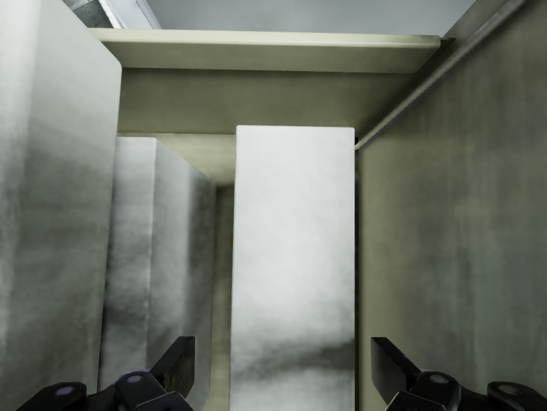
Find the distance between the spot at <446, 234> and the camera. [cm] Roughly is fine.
It's roughly 16cm from the lens.
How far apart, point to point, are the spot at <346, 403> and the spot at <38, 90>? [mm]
Roughly 182mm in a straight line.
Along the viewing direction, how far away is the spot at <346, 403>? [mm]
Estimated at 140mm.
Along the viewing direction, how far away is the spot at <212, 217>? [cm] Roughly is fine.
Depth: 30cm.
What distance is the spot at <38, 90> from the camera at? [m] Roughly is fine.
The camera is 0.10m from the spot at <38, 90>.
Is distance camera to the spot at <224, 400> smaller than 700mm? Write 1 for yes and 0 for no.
1
